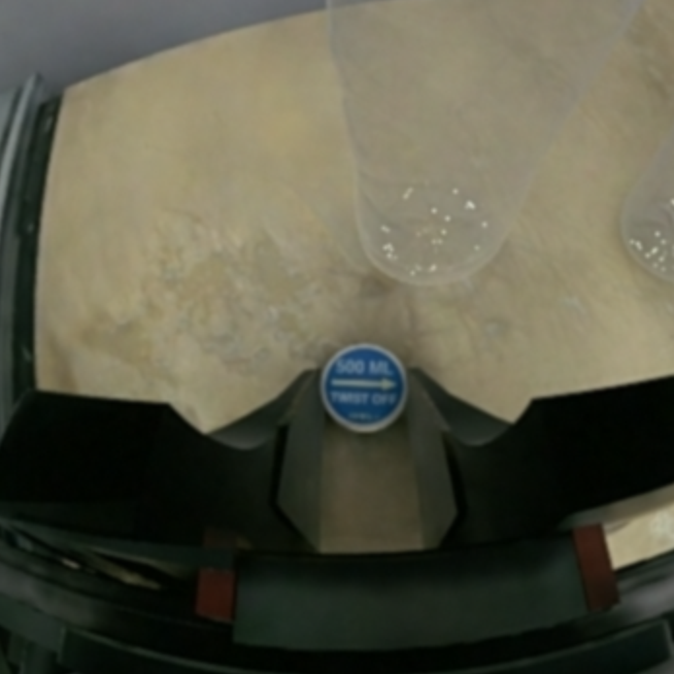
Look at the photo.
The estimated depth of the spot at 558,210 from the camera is 17.1 cm.
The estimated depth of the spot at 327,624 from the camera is 2.9 cm.
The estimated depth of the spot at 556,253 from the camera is 16.7 cm.
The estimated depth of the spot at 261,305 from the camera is 17.3 cm.
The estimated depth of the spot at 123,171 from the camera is 19.6 cm.
